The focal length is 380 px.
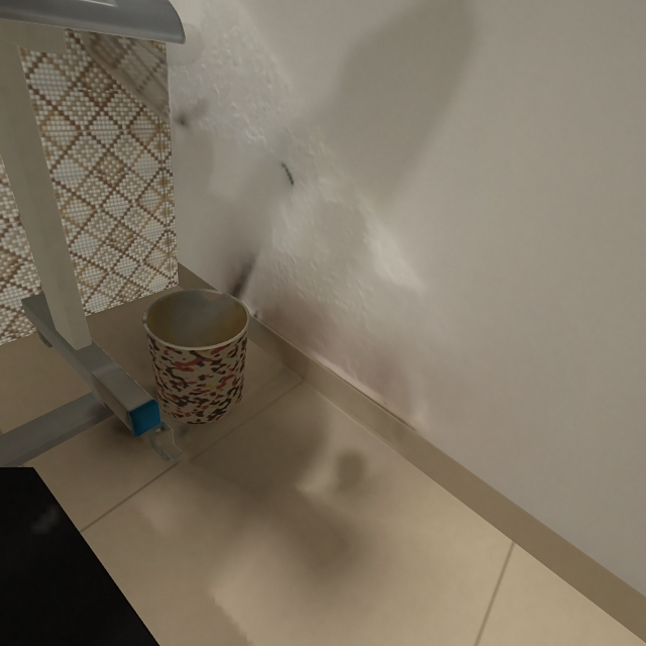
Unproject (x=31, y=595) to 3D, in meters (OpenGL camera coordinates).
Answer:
(-0.321, -0.300, -0.421)

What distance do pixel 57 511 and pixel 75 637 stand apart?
153mm

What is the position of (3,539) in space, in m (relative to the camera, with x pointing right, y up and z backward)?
(-0.383, -0.260, -0.459)

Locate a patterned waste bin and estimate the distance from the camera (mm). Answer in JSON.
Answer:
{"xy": [212, 358], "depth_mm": 804}

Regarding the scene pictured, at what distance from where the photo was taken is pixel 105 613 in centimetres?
41.9

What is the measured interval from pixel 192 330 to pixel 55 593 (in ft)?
2.106

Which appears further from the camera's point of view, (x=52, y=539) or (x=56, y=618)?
(x=52, y=539)

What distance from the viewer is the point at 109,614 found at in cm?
41.9

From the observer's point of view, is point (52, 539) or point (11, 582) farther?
point (52, 539)

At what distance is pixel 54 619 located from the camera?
0.408 m

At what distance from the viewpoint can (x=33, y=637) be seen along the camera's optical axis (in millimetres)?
394

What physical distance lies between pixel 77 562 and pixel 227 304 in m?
0.605

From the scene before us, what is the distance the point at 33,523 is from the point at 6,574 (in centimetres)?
5.7

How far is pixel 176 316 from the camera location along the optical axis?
950 mm

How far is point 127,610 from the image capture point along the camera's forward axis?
16.69 inches

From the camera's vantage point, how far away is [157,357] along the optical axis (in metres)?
0.813

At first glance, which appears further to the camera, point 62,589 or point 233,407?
point 233,407

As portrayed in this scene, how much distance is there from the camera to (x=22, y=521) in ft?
1.568
